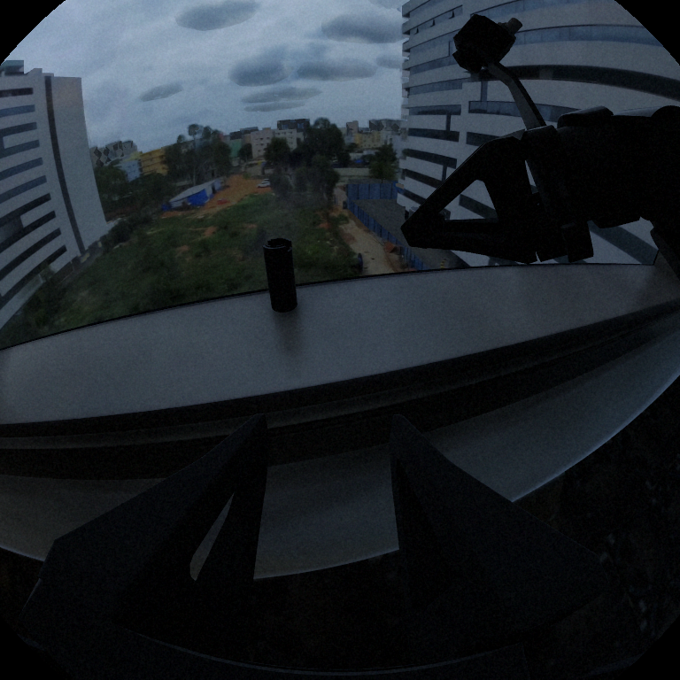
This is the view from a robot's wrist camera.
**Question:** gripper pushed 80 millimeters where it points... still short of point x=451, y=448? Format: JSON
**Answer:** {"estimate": true}

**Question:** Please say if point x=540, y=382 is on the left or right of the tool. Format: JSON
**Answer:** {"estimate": "right"}

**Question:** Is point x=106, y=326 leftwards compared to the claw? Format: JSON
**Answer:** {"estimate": true}

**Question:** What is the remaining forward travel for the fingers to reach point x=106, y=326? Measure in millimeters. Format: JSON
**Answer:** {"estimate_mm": 155}

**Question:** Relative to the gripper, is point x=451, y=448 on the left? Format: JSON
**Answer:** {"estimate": false}

